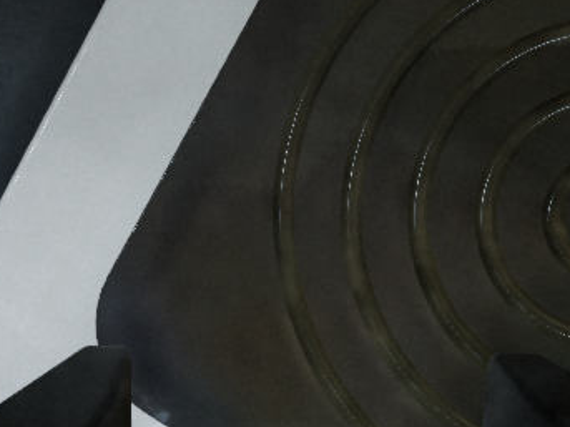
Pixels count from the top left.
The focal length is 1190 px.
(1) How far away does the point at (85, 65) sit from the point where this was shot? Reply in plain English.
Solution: The estimated depth of the point at (85, 65) from the camera is 17.3 centimeters.
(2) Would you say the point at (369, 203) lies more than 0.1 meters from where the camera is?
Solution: Yes
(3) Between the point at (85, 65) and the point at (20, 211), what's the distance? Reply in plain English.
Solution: The straight-line distance between the point at (85, 65) and the point at (20, 211) is 2.4 centimeters.
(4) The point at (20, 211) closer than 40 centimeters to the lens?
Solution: Yes
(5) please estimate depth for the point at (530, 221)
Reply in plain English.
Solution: The point at (530, 221) lies at roughly 16.3 centimeters from the camera.
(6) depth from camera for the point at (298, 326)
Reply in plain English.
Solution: The camera sees the point at (298, 326) at a depth of 16.9 centimeters.
